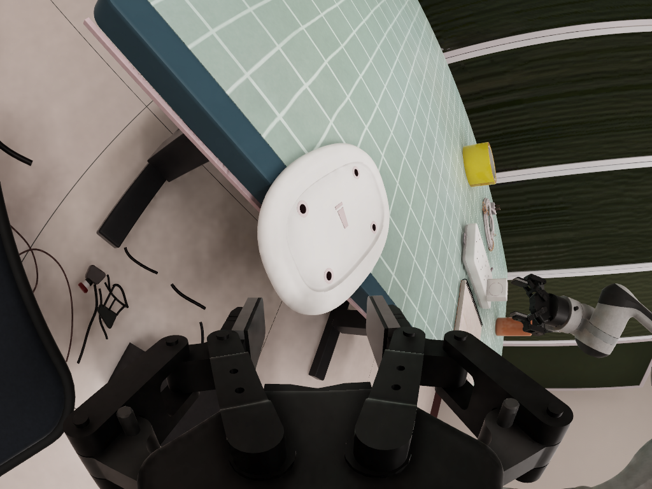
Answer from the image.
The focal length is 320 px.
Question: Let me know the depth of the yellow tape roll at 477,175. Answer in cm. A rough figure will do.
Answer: about 65 centimeters

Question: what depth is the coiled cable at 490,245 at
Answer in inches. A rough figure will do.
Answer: about 32 inches

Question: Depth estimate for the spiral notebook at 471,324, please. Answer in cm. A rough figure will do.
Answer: about 57 centimeters

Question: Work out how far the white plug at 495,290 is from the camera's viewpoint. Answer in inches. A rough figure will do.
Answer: about 24 inches

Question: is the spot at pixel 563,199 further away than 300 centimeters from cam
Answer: nope

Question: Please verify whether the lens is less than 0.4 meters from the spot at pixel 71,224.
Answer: nope

